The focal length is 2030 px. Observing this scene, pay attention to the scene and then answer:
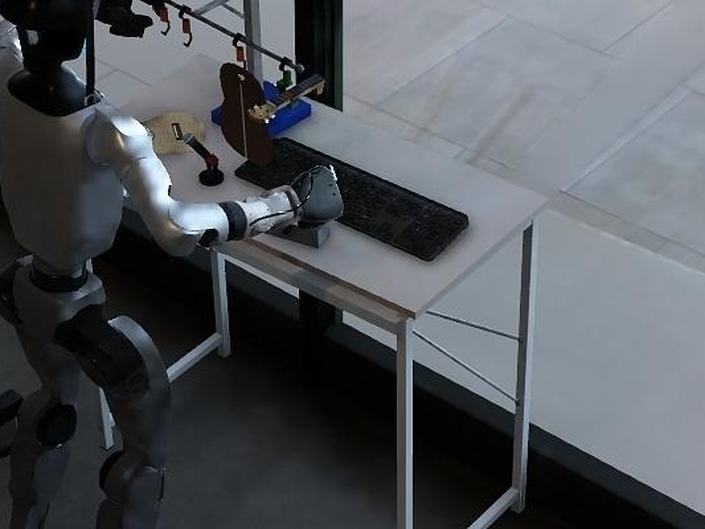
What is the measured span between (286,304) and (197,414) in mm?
294

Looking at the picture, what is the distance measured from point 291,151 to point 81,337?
541mm

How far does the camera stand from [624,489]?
3780 mm

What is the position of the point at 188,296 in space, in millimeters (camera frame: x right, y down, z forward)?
(-358, 71, 4421)

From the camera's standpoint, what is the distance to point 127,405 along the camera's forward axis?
3.38m

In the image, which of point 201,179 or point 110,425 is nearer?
point 201,179

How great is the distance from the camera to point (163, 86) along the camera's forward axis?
12.468ft

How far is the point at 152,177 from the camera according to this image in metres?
3.00

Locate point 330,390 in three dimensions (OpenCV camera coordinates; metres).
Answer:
(-0.047, 0.263, 4.225)

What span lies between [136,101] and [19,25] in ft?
2.56

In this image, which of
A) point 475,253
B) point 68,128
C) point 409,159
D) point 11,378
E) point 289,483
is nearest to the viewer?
point 68,128

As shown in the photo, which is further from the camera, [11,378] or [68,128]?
[11,378]

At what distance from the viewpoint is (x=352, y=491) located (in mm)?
3988

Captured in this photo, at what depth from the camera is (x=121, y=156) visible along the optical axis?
9.914 feet

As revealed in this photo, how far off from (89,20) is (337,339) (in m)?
1.31

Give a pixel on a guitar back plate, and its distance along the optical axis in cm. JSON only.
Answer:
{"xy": [246, 134], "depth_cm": 349.2}

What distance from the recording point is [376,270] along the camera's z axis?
334.6 cm

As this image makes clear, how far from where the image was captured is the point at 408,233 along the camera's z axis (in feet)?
11.17
